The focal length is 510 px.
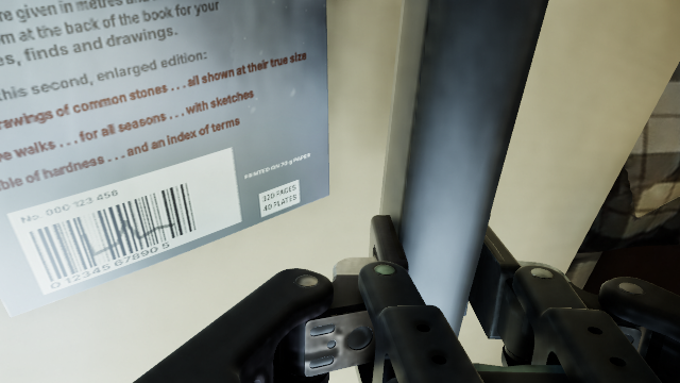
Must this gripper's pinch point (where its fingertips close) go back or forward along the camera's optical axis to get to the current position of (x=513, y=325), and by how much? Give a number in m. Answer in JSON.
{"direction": "back", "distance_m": 0.042}

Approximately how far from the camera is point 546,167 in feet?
1.154

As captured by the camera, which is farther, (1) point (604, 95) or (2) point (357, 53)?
(1) point (604, 95)

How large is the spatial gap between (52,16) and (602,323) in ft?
0.428

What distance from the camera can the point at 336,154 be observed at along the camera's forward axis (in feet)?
0.749

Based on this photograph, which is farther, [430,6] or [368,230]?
[368,230]

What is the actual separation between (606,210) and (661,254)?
1.472 ft

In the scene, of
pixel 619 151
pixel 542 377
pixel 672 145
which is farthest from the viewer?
pixel 672 145

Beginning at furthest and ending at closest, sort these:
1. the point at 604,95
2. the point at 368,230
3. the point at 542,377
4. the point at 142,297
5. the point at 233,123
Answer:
the point at 604,95 > the point at 368,230 > the point at 142,297 > the point at 233,123 > the point at 542,377

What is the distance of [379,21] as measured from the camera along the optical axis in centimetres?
20.9

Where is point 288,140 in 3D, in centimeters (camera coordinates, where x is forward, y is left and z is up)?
(17.0, 1.7, 1.7)

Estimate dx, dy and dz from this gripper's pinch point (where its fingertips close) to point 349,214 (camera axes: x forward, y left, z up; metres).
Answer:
(0.086, 0.023, 0.005)

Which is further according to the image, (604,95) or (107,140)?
(604,95)

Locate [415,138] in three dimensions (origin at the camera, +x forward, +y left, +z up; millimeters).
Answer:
(122, -18, 13)

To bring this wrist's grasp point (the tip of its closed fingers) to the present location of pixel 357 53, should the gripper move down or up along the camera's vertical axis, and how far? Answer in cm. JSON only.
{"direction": "up", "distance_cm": 7.3}

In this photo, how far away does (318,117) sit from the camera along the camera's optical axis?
0.567 feet

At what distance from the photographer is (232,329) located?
0.094 m

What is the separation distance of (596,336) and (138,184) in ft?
0.392

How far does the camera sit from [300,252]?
24.4cm

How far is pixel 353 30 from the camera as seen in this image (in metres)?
0.203

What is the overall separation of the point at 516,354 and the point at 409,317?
46 millimetres

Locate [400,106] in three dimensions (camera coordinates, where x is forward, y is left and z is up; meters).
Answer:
(0.144, -0.017, 0.024)

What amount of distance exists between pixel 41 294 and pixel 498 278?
0.412ft

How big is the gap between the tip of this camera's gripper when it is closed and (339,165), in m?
0.078

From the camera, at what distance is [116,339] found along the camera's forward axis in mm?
204

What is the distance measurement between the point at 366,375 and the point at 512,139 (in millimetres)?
227

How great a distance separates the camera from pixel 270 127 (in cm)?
16.3
